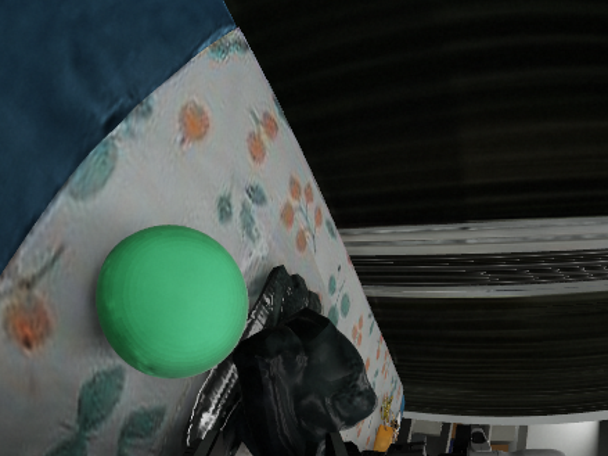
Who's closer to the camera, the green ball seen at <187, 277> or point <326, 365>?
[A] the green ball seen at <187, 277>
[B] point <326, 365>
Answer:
[A] the green ball seen at <187, 277>
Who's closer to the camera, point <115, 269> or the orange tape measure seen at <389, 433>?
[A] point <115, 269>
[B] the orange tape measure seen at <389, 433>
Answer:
[A] point <115, 269>
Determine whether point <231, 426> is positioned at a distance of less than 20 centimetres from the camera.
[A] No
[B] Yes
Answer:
[B] Yes
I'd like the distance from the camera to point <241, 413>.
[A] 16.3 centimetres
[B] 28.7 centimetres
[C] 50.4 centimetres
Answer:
[A] 16.3 centimetres
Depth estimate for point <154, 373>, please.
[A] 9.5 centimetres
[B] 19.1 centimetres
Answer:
[A] 9.5 centimetres
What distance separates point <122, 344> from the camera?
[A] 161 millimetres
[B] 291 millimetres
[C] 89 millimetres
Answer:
[C] 89 millimetres
